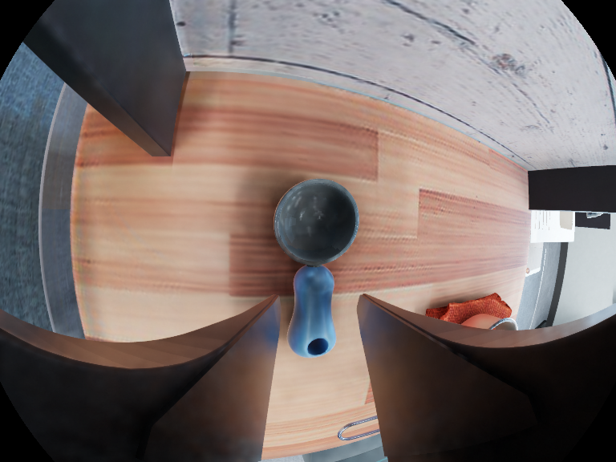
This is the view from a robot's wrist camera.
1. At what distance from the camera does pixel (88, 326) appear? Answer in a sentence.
Seen from the camera, pixel (88, 326) lies at a depth of 8.2 cm.
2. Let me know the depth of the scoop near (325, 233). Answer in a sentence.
The photo places the scoop near (325, 233) at a depth of 11.2 cm.
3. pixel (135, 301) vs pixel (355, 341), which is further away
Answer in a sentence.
Of pixel (135, 301) and pixel (355, 341), the one farther from the camera is pixel (355, 341).
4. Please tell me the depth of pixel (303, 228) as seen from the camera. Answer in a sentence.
Judging by eye, pixel (303, 228) is 11.1 cm from the camera.
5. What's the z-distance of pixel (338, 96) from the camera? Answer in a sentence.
The estimated depth of pixel (338, 96) from the camera is 11.3 cm.
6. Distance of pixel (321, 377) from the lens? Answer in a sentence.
The camera's distance to pixel (321, 377) comes out to 12.2 cm.
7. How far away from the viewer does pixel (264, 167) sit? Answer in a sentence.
Pixel (264, 167) lies at roughly 10.6 cm from the camera.
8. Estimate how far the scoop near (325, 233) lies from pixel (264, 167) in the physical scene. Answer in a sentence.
The real-world distance between pixel (264, 167) and the scoop near (325, 233) is approximately 4.2 cm.
